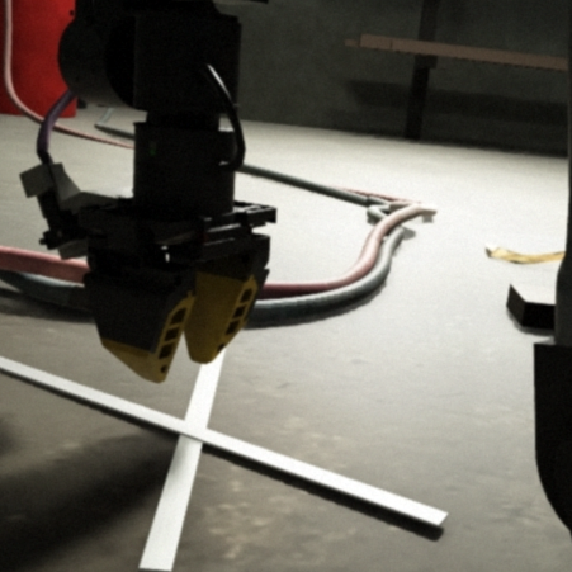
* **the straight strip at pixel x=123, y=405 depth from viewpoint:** 20.7 inches
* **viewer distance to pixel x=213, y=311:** 20.0 inches
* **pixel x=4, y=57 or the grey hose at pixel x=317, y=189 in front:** The grey hose at pixel x=317, y=189
